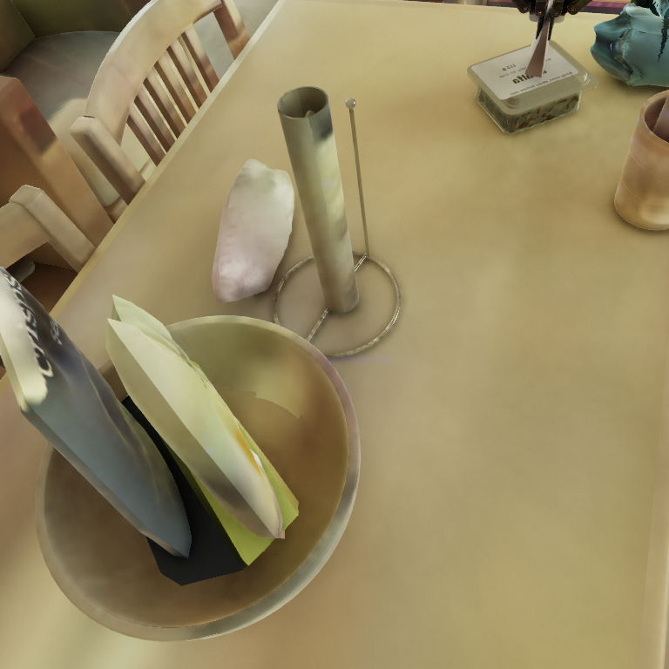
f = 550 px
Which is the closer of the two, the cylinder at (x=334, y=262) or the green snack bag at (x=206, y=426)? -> The green snack bag
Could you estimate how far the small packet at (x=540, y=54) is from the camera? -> 722 mm
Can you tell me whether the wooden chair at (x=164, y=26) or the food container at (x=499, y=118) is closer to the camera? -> The food container
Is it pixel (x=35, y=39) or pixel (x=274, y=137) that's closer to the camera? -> Pixel (x=274, y=137)
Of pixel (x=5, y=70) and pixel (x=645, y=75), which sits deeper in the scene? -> Pixel (x=5, y=70)
